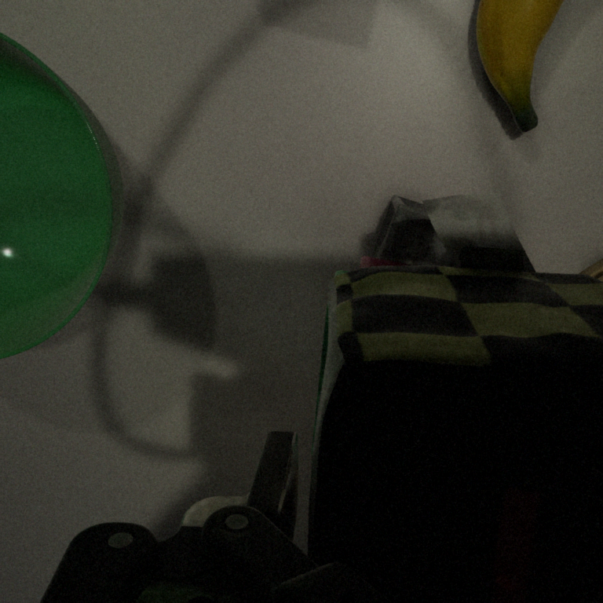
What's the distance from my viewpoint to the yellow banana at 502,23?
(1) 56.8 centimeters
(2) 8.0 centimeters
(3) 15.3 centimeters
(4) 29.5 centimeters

(4) 29.5 centimeters

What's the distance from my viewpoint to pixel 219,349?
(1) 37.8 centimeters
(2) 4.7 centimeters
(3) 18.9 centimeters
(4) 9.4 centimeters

(1) 37.8 centimeters

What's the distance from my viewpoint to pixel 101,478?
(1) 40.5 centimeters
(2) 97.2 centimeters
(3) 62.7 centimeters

(1) 40.5 centimeters

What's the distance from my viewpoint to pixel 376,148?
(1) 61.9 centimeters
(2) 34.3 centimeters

(2) 34.3 centimeters

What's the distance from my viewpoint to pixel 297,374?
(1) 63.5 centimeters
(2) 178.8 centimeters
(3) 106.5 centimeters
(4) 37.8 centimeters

(4) 37.8 centimeters

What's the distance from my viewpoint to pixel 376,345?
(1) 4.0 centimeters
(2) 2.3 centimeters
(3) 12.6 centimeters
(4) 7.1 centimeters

(3) 12.6 centimeters

